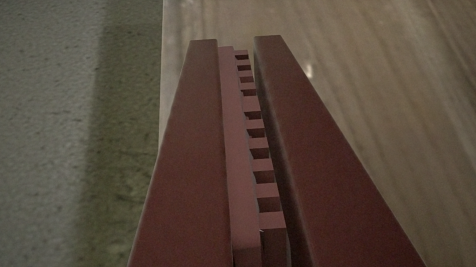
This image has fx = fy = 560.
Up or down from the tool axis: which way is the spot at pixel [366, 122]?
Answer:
Go down.
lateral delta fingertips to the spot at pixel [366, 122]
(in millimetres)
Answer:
It comes to 54 millimetres to the right.
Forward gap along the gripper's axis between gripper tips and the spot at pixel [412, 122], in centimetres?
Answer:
Approx. 11.2 centimetres.
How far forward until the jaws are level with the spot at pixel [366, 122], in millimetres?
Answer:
The spot at pixel [366, 122]: 113 millimetres.
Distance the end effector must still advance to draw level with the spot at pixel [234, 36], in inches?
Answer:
6.6 inches in the pointing direction.
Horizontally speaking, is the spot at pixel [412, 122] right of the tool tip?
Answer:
Yes
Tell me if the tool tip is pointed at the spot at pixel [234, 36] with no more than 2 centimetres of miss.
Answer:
No
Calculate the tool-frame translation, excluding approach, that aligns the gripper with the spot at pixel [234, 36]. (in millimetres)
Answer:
Shift 7 millimetres to the right and 40 millimetres down.
